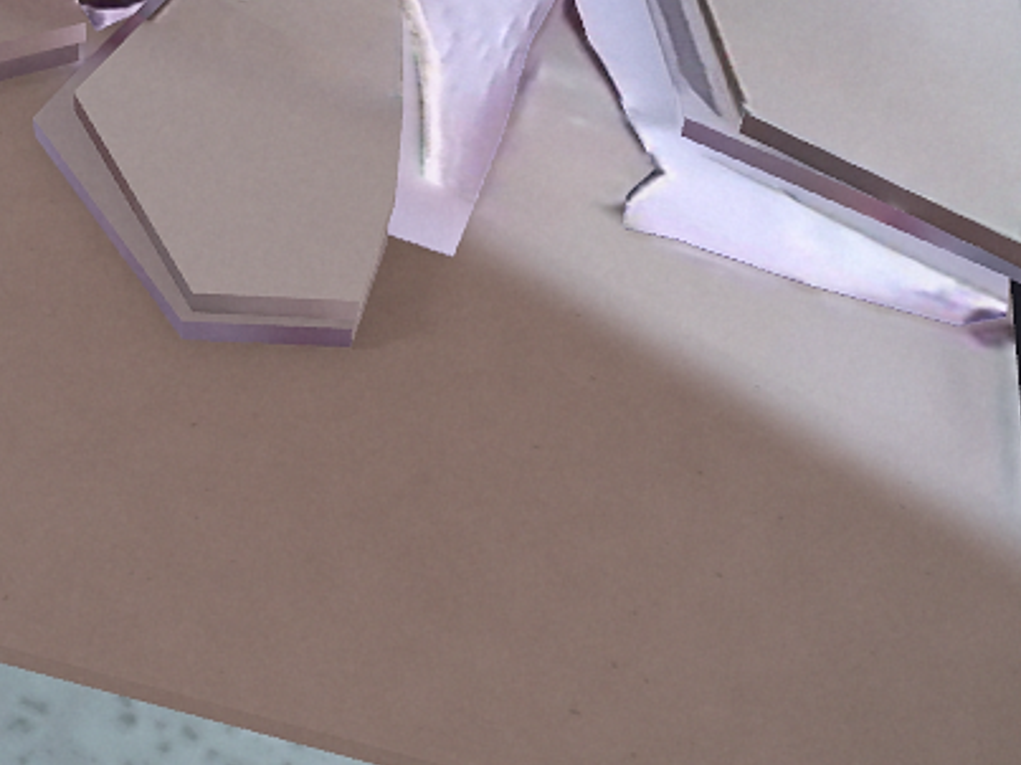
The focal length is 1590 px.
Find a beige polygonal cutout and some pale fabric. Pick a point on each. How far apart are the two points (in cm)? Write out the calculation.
Beige polygonal cutout: pixel (239, 155), depth ≈ 101.8 cm
Pale fabric: pixel (779, 221), depth ≈ 106.2 cm
Gap across the image ≈ 35.9 cm
Depth gap = 106.2 - 101.8 = 4.4 cm
Total distance = √(gap across the image² + depth gap²) = √(35.9² + 4.4²) = 36.2 cm
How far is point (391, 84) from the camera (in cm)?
108.2
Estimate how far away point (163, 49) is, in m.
1.092
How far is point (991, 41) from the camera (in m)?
1.176
